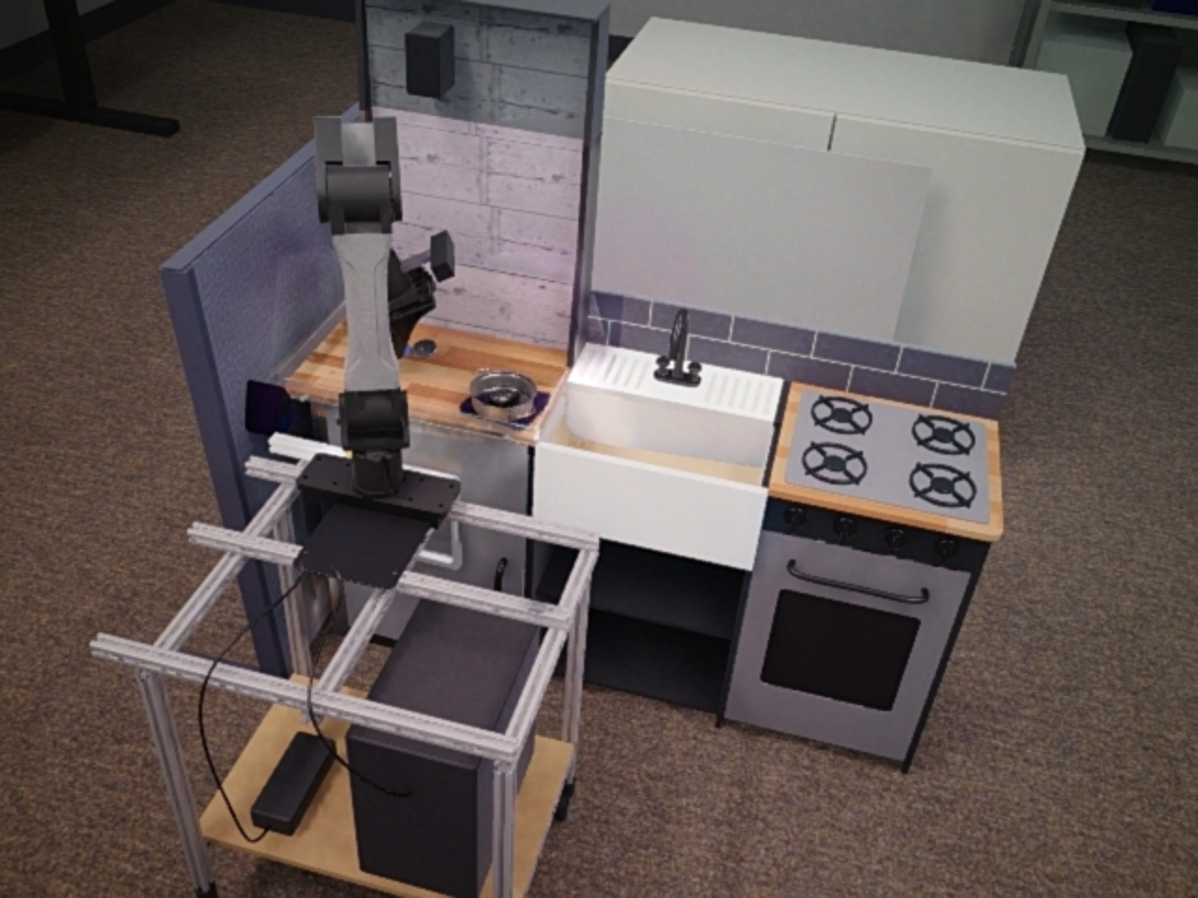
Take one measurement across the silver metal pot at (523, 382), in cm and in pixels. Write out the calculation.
Physical size ≈ 9.1 cm
Opposite edges: (469, 392), (533, 397)
Size in the image = √((533 − 469)² + (397 − 392)²) = 64 px
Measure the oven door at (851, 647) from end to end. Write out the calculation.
Physical size ≈ 28.5 cm
Opposite edges: (743, 625), (937, 666)
Size in the image = √((937 − 743)² + (666 − 625)²) = 198 px
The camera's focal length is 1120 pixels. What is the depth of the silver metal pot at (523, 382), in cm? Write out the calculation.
Depth = focal length × physical size / size in the image = 1120 × 9.1 / 64 = 159.2 cm
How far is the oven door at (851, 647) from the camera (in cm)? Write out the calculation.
Depth = focal length × physical size / size in the image = 1120 × 28.5 / 198 = 161.2 cm
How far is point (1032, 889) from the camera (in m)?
1.62
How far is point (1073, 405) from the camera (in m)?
2.67
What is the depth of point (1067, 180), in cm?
204.2
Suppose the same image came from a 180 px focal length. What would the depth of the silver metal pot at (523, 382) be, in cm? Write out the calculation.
Depth = focal length × physical size / size in the image = 180 × 9.1 / 64 = 25.6 cm
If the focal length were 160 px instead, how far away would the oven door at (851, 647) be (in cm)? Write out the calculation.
Depth = focal length × physical size / size in the image = 160 × 28.5 / 198 = 23.0 cm
